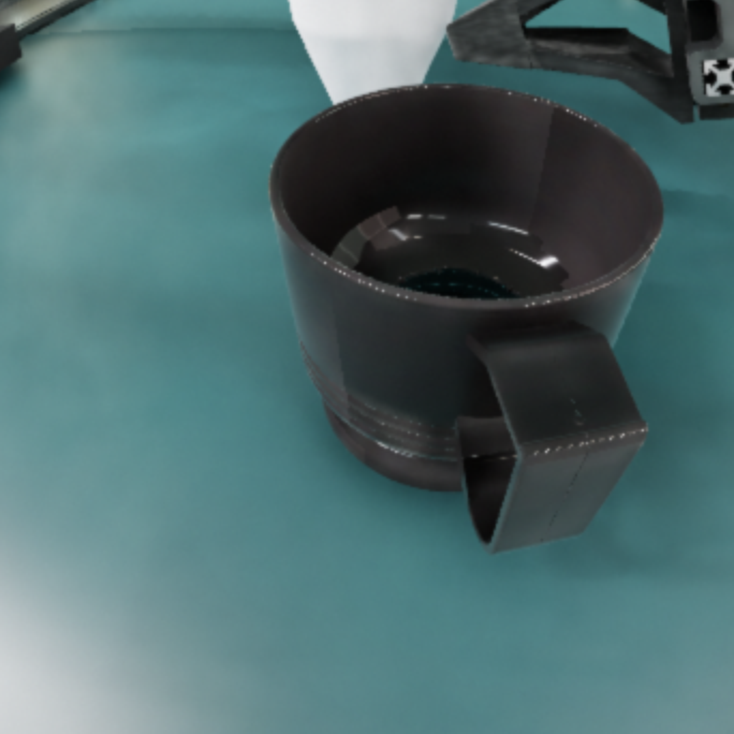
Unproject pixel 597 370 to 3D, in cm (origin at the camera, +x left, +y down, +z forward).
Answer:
(-2.9, 0.1, 6.9)

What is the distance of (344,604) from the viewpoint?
11.7cm

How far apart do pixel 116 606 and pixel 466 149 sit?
139 mm

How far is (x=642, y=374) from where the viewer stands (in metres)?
0.150

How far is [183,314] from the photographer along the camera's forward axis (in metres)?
0.172

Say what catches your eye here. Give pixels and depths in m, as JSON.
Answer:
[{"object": "white cup", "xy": [374, 13], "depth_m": 0.175}, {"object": "dark handled container", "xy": [541, 219], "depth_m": 0.140}]

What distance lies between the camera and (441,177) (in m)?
0.143

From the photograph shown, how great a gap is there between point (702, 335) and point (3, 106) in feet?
1.287

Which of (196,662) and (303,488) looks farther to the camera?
(303,488)

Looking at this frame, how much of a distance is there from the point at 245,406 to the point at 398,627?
0.069 m

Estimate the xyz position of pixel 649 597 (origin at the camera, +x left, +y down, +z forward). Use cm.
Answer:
(-6.1, 5.4, 11.1)

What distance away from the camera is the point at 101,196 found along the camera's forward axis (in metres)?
0.214

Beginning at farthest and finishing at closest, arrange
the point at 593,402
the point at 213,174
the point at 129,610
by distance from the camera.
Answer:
the point at 213,174 → the point at 129,610 → the point at 593,402

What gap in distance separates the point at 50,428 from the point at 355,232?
0.335ft

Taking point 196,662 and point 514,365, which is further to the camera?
point 196,662

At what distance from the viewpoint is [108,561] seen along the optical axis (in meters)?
0.123

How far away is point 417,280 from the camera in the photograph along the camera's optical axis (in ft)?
0.519

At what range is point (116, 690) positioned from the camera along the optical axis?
4.11 inches
